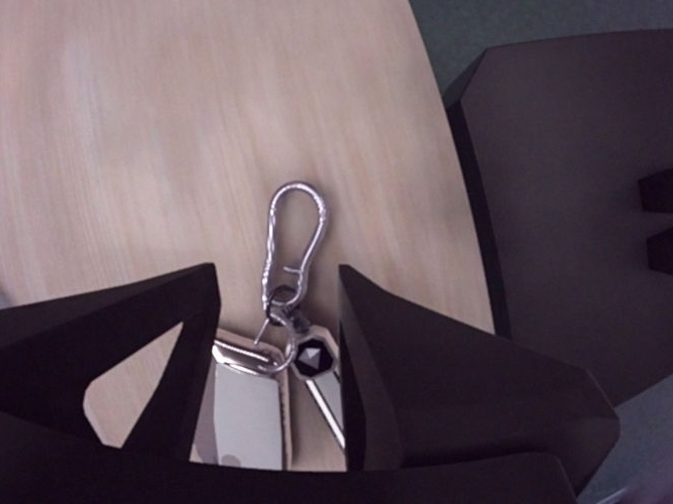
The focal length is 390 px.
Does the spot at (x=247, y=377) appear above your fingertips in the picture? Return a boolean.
false

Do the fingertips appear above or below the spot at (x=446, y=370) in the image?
above

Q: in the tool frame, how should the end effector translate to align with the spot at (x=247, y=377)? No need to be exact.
1 inch to the left; 2 inches down

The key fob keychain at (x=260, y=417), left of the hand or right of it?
left

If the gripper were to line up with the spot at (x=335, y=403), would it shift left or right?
right

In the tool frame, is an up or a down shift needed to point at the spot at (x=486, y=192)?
down

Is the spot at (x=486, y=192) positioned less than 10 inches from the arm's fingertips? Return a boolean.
false

